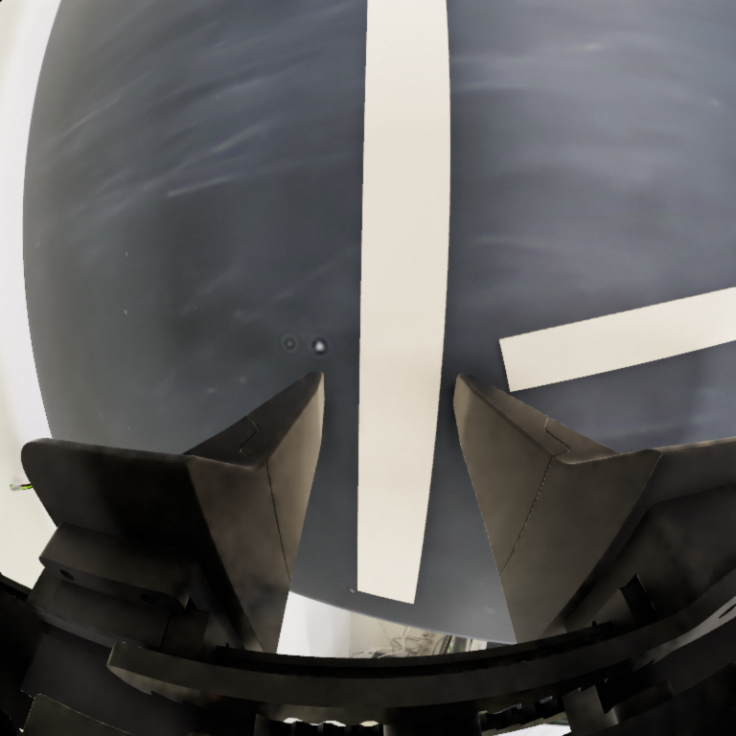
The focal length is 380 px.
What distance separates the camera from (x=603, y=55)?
0.072m

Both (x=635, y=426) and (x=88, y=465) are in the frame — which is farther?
(x=635, y=426)

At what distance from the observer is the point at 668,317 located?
0.088 meters

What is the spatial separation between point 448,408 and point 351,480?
4.8 cm

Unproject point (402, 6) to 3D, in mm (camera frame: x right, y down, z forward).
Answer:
(11, -118, 85)

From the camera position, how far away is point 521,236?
0.099m

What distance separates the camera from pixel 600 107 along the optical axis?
0.079 m

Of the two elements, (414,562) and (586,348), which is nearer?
(586,348)

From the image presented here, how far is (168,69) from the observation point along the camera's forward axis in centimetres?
11.8

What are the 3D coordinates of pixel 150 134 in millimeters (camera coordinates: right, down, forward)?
(-96, -104, 129)

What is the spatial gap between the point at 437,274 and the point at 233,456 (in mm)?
77

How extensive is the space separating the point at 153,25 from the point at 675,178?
229 millimetres

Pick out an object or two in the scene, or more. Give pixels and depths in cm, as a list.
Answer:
- beige cardboard strip (402,266): 11.1 cm
- narrow beige cardboard offcut (541,366): 10.5 cm

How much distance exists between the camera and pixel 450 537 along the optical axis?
0.435 feet

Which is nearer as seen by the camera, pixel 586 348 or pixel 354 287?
pixel 586 348

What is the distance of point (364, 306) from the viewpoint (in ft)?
0.386

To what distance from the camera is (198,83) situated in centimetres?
11.5

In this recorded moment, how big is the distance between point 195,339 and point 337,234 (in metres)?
0.076
